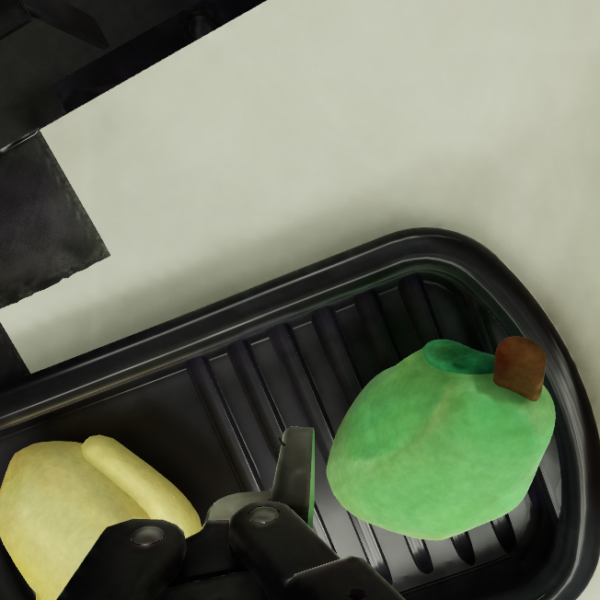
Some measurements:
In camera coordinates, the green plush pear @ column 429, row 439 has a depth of 19 centimetres.
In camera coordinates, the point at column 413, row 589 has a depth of 27 centimetres.
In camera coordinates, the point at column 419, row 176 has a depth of 25 centimetres.
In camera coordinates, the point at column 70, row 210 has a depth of 26 centimetres.
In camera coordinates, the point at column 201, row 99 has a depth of 25 centimetres.
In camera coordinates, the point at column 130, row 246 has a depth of 26 centimetres.
